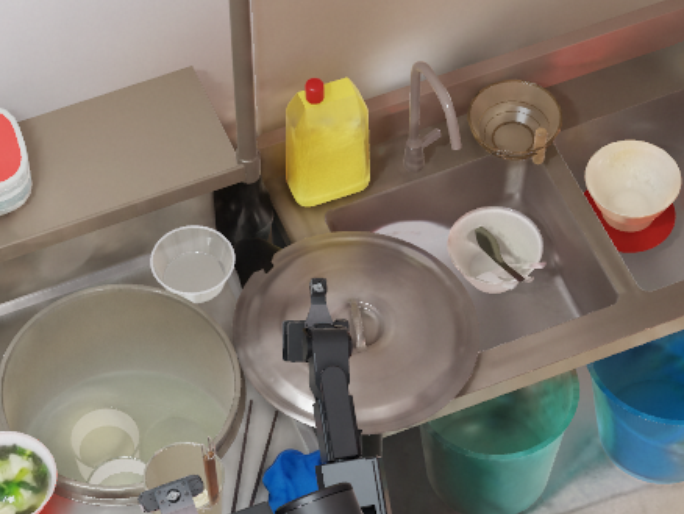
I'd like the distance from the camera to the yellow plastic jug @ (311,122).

4.51 m

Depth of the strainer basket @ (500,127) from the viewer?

4.80 m

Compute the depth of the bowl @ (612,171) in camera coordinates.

4.87 m

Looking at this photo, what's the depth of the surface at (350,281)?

4.55 m

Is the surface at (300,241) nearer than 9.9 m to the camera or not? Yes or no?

yes

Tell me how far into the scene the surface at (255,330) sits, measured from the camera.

4.48 m

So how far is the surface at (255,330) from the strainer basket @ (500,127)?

0.65 m

